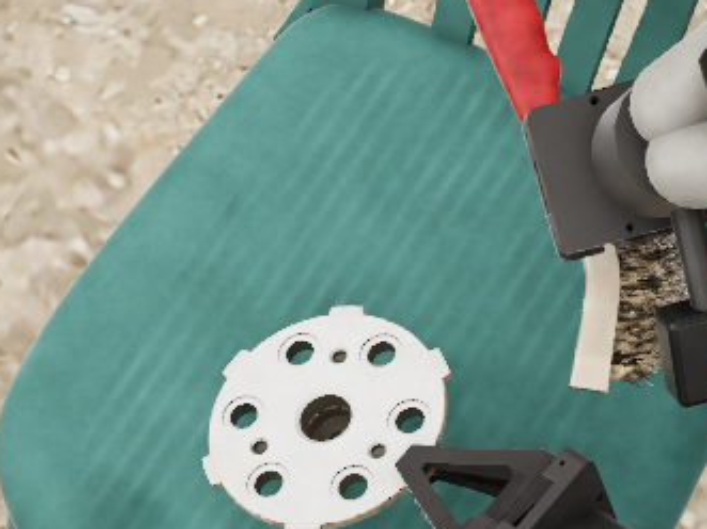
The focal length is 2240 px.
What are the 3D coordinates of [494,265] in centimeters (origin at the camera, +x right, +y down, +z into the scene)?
(7.6, 0.1, 122.1)

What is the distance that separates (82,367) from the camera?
119.7 cm

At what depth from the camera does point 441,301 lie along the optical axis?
1.21 m

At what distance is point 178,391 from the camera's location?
1191mm

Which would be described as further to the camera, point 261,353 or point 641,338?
point 261,353

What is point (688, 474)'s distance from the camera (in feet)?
3.87

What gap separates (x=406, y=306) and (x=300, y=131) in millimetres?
122

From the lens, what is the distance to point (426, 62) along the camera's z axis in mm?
1275

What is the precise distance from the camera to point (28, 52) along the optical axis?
1747mm

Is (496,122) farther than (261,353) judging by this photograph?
Yes

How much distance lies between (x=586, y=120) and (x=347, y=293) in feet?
0.89

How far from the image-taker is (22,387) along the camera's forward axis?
119.7 centimetres

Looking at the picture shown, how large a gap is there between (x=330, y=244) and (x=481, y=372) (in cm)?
11.1

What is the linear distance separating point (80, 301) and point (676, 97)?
1.396ft

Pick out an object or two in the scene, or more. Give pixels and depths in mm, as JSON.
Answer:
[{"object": "metal hub plate", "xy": [323, 391], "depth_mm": 1106}]

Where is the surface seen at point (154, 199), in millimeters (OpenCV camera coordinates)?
(-110, -36, 1244)

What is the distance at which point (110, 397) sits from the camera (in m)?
1.19

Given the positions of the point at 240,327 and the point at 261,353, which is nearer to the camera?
the point at 261,353
